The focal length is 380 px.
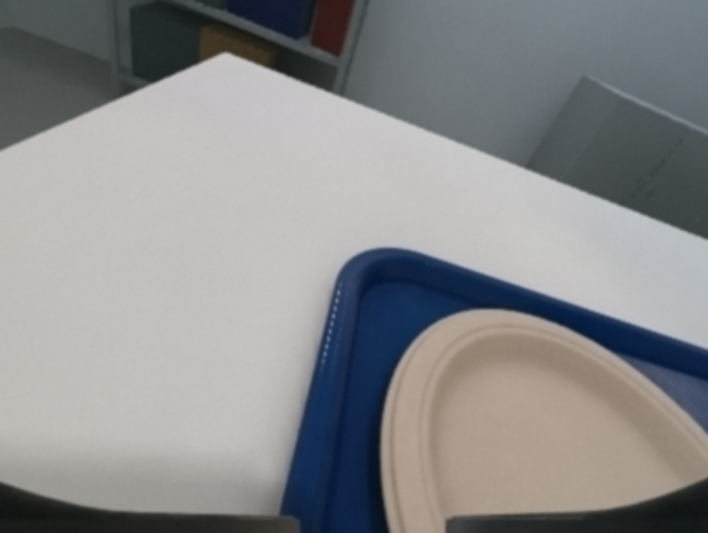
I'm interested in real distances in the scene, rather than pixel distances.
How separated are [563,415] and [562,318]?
9.5cm

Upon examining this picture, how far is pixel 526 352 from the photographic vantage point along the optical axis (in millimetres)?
241

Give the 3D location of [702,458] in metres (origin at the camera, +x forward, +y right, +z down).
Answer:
(0.205, 0.204, 0.114)

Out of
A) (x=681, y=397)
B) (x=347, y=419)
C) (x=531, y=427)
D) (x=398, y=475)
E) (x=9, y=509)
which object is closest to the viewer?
(x=9, y=509)

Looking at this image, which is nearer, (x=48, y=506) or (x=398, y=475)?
(x=48, y=506)

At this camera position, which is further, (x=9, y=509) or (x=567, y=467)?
(x=567, y=467)

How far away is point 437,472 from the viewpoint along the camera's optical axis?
0.551 feet

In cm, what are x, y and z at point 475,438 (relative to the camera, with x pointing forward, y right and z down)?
(18.9, 6.3, 9.0)

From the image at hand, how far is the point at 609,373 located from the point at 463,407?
117 millimetres

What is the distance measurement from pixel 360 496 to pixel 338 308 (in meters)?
0.09

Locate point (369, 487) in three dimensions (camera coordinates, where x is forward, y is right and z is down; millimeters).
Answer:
(161, 7, 97)

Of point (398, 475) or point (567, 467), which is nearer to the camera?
point (398, 475)

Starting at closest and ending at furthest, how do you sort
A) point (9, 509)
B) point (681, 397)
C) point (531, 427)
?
point (9, 509) → point (531, 427) → point (681, 397)

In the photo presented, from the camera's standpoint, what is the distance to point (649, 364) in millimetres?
293

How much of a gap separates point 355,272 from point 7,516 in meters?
0.22

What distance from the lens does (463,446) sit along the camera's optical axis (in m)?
0.18

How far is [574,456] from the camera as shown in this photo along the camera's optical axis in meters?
0.20

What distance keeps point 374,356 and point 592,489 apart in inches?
5.22

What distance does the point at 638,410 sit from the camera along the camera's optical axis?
0.750ft

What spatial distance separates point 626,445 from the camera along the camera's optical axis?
21.5cm

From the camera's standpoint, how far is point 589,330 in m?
0.29

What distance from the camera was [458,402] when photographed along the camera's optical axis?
0.20 metres

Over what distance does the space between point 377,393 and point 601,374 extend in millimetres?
158
